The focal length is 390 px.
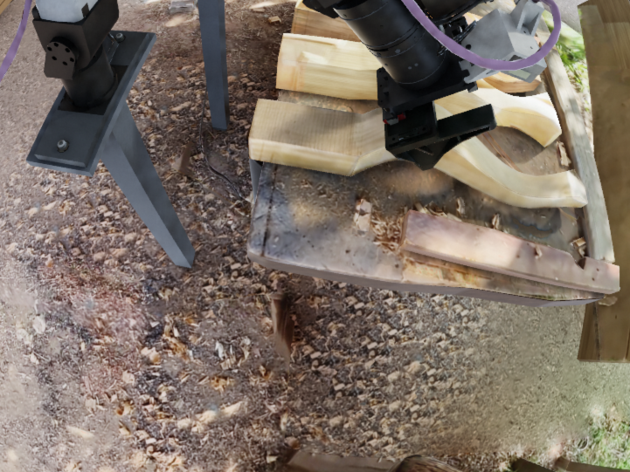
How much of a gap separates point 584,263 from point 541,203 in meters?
0.100

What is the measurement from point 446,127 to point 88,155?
1.217 ft

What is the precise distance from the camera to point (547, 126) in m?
0.460

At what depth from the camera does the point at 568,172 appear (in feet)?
1.424

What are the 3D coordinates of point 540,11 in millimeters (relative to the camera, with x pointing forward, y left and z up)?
(246, -190, 184)

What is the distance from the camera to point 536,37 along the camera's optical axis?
1.849 feet

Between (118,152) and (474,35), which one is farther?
(118,152)

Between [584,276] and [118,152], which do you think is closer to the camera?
[584,276]

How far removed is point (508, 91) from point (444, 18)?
36.1 cm

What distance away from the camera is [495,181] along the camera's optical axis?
16.33 inches

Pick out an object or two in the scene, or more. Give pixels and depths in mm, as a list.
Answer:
- wooden strip (447, 232): 405 mm
- light wood curved leg (299, 142): 385 mm

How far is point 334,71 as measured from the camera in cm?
42.3

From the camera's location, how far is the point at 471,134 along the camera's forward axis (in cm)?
30.5

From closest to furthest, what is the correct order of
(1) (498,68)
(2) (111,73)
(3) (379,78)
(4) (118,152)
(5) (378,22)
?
(1) (498,68) < (5) (378,22) < (3) (379,78) < (2) (111,73) < (4) (118,152)

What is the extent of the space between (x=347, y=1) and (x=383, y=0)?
0.027 m

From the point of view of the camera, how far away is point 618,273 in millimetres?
422

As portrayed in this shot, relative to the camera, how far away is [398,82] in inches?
12.34

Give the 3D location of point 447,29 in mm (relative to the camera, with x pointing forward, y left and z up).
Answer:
(310, -124, 191)
